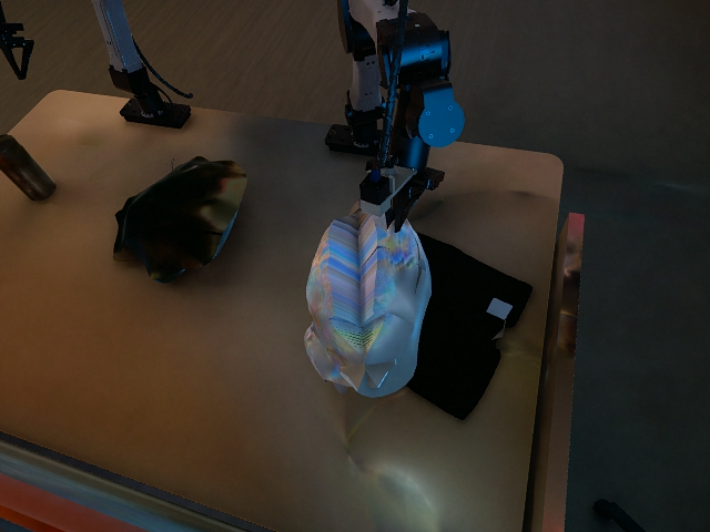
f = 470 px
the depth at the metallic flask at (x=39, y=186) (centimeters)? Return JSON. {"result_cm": 117.8}
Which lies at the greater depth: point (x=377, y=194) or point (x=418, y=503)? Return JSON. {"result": "point (x=418, y=503)"}
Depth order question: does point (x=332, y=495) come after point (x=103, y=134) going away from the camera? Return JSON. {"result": false}
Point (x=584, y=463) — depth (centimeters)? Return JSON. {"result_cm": 141.8}
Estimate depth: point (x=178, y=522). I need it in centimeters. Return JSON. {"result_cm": 71.4}
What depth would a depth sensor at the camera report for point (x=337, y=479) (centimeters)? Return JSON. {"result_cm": 77.3}
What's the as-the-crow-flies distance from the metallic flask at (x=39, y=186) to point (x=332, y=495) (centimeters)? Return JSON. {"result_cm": 102.9}
